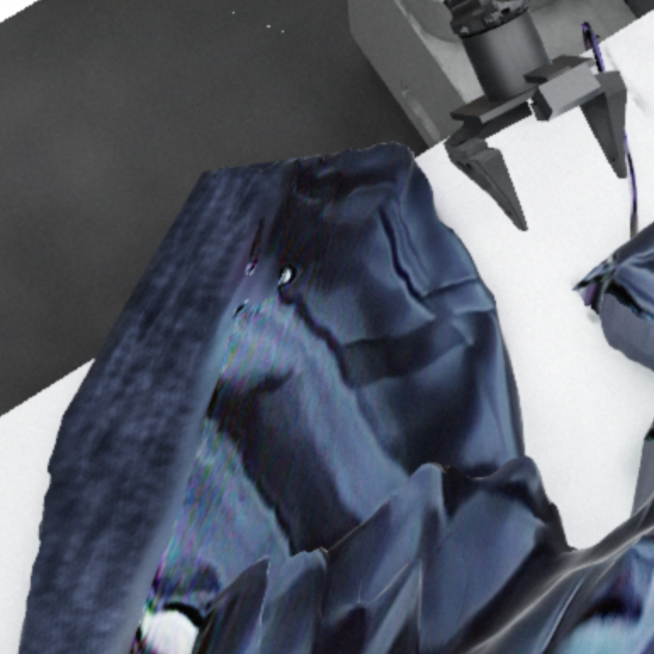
the spot at pixel (72, 569) distance from viewpoint (m): 3.16
sensor-to-spot at pixel (143, 55) distance (m): 4.34
depth to the spot at pixel (191, 170) (m): 4.26
the spot at pixel (107, 498) depth value (m): 3.19
the spot at pixel (500, 527) depth estimate (m): 3.11
the spot at pixel (360, 452) distance from viewpoint (m): 3.17
straight-line distance the spot at pixel (206, 495) to the spot at pixel (72, 569) (m): 0.12
